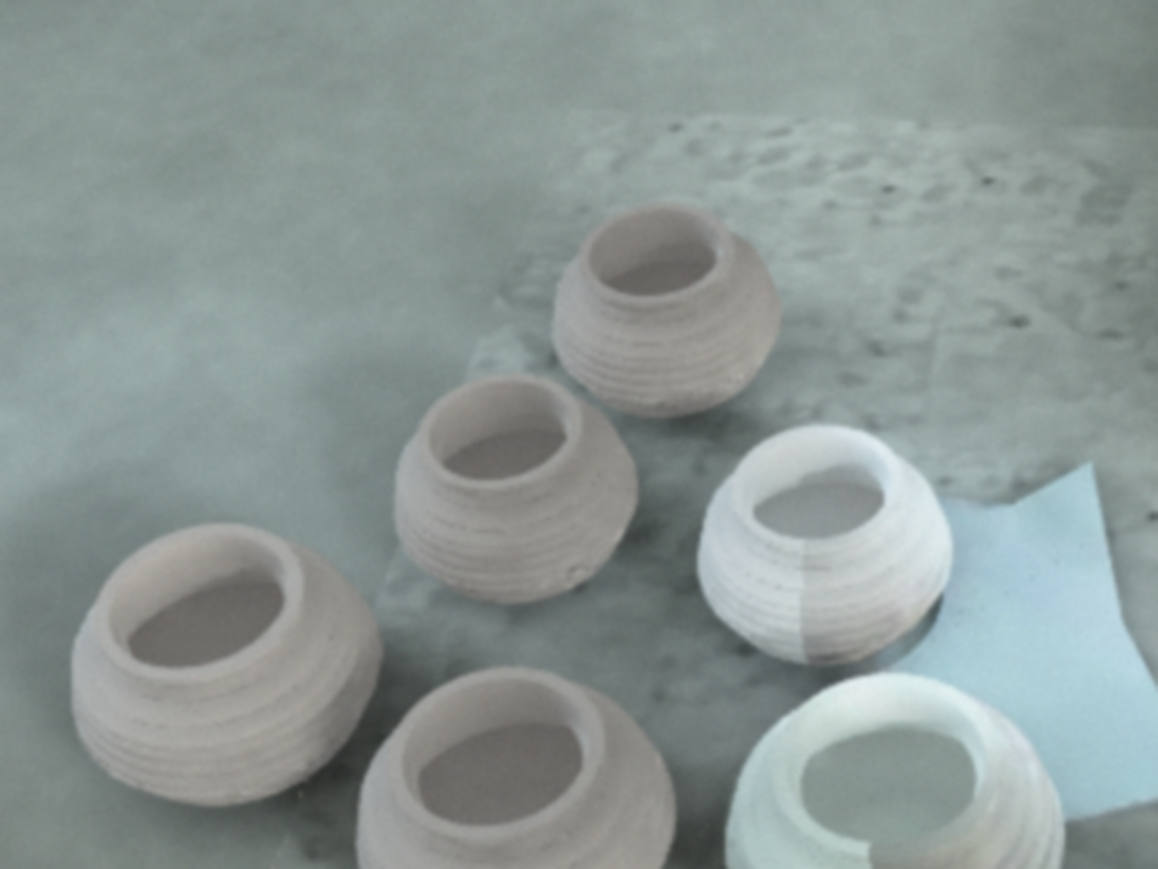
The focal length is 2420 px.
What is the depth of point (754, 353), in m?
1.05
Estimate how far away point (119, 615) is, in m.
0.93
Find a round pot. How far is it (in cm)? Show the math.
Pixel: (216, 708)
Opposite edges: (158, 797), (287, 538)
Apparent size = √((287 − 158)² + (797 − 538)²) = 289 px
Physical size ≈ 11.1 cm
Depth = focal length × physical size ÷ apparent size = 2420 × 11.1 ÷ 289 = 92.9 cm
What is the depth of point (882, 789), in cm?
91.0
